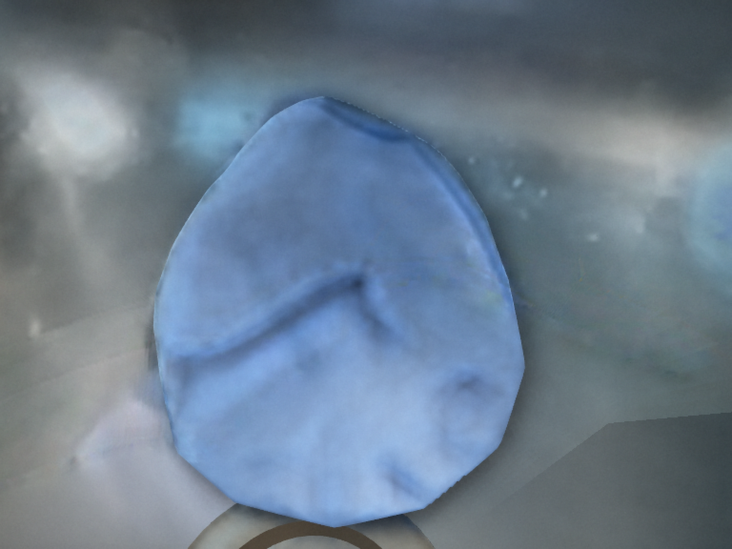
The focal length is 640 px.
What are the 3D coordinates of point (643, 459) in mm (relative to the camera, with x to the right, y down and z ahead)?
(81, 54, 187)

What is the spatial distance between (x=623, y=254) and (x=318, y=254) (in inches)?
4.19

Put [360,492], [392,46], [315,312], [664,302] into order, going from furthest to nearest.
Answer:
[392,46] → [664,302] → [315,312] → [360,492]

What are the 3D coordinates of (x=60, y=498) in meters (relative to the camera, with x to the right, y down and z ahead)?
(-0.089, 0.065, 0.187)

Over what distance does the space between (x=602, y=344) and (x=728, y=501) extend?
0.181 ft

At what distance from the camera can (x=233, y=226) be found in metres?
0.195

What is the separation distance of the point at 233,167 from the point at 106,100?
2.85 inches

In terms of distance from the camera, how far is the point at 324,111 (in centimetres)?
23.6

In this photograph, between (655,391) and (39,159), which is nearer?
(655,391)

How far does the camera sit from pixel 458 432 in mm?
175

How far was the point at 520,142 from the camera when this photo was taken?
0.776ft

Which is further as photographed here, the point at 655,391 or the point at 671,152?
the point at 671,152

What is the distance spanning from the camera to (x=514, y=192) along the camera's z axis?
0.234 metres

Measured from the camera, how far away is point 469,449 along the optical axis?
175 millimetres

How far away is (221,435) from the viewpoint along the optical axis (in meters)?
0.169

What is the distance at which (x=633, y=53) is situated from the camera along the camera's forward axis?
0.706 ft

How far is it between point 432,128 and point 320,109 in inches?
1.67
